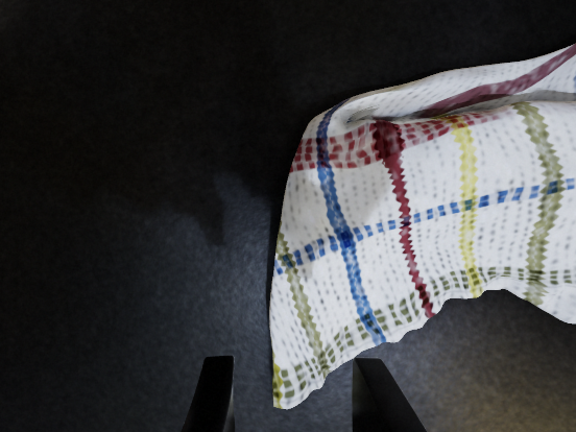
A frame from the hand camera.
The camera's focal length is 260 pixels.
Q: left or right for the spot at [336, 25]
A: Right, that's it.
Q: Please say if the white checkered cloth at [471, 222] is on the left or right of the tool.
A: Pretty sure it's right.
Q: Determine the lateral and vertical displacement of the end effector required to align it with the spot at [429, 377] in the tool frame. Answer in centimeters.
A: It's 7.8 cm right and 4.7 cm down in the gripper's frame.
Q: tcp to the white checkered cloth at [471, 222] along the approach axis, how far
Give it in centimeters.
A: 4.8 cm along the approach axis.
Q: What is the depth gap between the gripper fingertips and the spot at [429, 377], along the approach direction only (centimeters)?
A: Around 6.7 cm to go.
